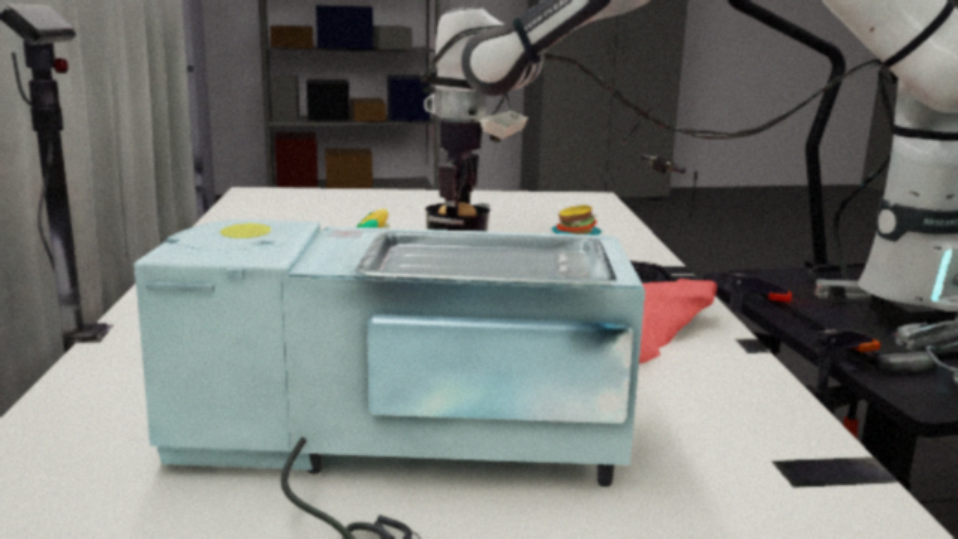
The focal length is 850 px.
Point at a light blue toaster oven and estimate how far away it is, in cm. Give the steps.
Location: (225, 357)
Edge pixels: (140, 339), (639, 363)
Span in the image = √((639 − 140)² + (363 − 339)²) = 500 px
Actual span ≈ 44.5 cm
Distance = focal length × actual span ÷ span in the image = 850 × 44.5 ÷ 500 = 75.7 cm
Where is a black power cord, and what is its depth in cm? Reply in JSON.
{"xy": [298, 503], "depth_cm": 71.2}
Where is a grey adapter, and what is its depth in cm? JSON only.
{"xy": [894, 364], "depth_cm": 114.1}
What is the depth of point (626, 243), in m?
1.646
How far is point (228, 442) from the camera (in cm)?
79.3
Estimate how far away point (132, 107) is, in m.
1.608
